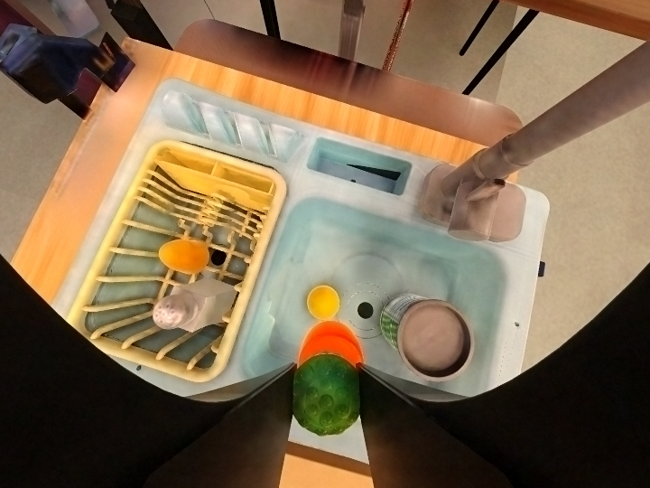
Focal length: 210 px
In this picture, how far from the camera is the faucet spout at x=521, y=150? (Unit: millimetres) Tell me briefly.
It's roughly 114 mm from the lens.
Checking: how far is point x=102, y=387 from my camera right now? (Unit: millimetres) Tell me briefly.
Close to 17 mm.
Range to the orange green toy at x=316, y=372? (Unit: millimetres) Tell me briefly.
That's 89 mm.
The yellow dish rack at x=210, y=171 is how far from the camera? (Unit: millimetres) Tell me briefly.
Roughly 214 mm.
